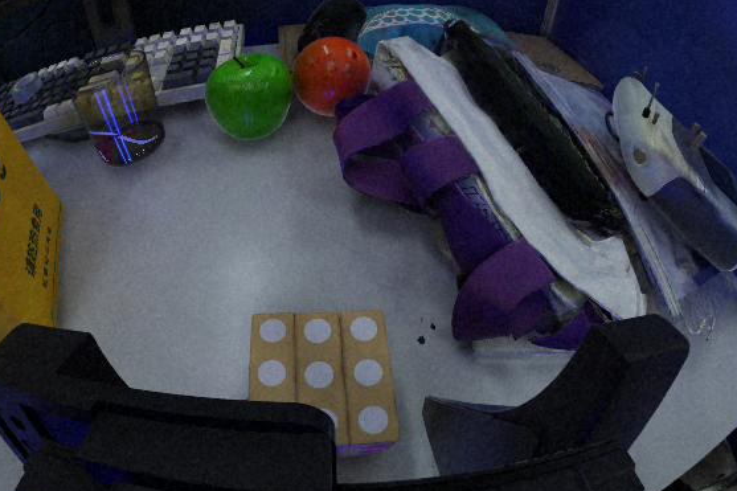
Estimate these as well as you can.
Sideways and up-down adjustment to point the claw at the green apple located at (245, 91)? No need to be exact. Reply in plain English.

3 in to the left and 5 in up in the gripper frame.

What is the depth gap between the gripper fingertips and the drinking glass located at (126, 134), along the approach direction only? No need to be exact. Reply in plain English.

7 in forward.

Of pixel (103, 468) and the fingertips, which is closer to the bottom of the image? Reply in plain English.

Pixel (103, 468) is closer to the bottom edge than the fingertips.

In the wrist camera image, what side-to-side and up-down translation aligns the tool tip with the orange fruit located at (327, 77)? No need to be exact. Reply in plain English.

About 0 in to the left and 5 in up.

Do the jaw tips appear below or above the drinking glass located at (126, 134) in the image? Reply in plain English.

In the image, the jaw tips are below the drinking glass located at (126, 134).

